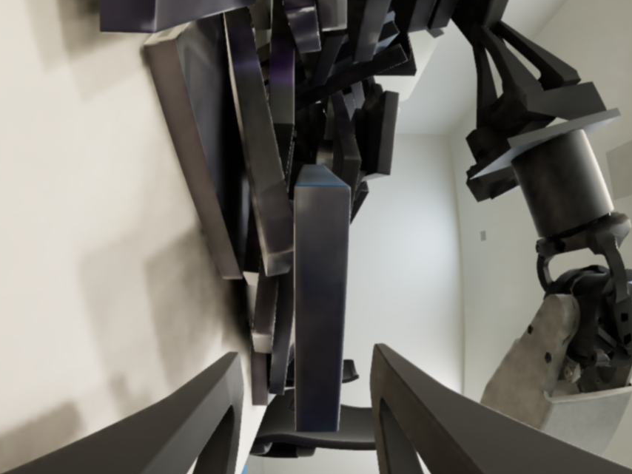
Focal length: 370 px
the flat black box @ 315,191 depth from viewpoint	4.3 inches.
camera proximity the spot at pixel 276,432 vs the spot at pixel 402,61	The spot at pixel 402,61.
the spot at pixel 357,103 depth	23.0 inches.
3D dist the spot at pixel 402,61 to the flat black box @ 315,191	12.5 inches.
